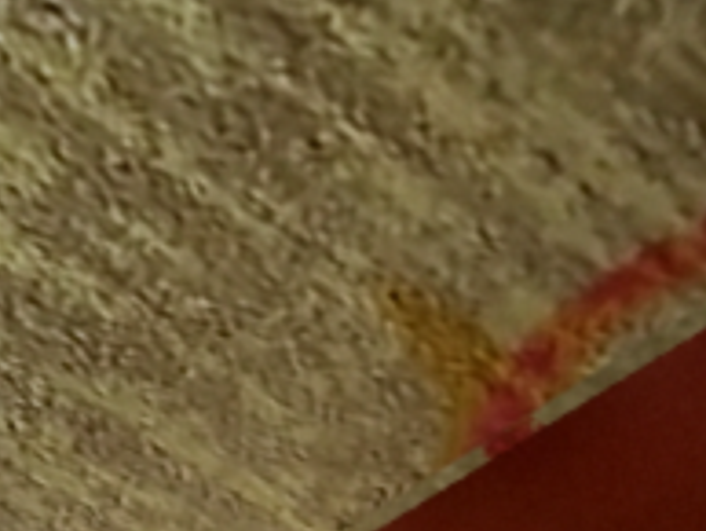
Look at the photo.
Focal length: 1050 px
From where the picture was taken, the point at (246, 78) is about 7.1 in away.
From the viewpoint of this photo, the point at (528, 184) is 7.6 in away.
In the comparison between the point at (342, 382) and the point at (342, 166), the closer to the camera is the point at (342, 166).
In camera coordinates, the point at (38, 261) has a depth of 8.0 in.
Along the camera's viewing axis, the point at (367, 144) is 7.4 in out.
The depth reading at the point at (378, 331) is 8.4 in.
